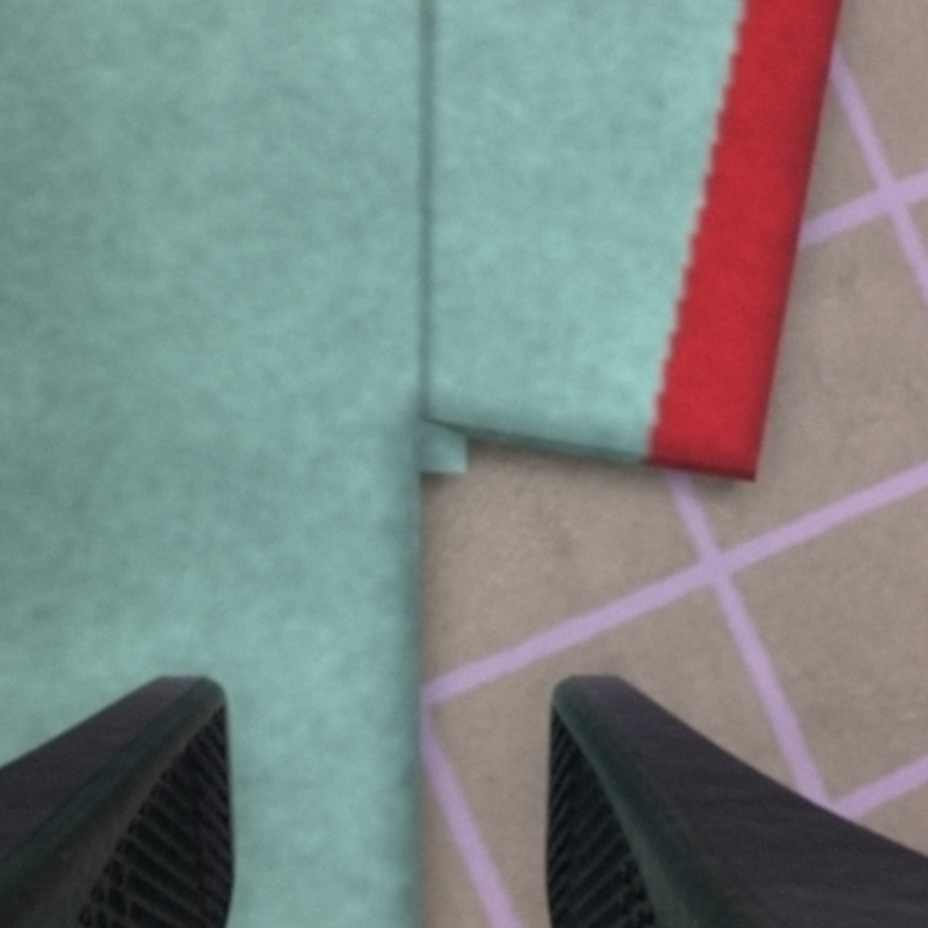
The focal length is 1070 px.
> Does the surface at x=621, y=274 appear on the left or right relative to the tool tip? Tell me briefly.
Right for the surface at x=621, y=274.
> Left or right: where is the surface at x=723, y=606 relative to the jaws? Answer in a sentence.
That's right.
> Tell me whether the surface at x=621, y=274 is above or below the gripper axis in the wrist view, and how far. Use inches. Tell me briefly.
Should be 1.7 inches up.
> How far forward is the surface at x=723, y=606, measured from the fingertips along where the gripper points in inches? Tell me briefly.
Estimated 2.0 inches.
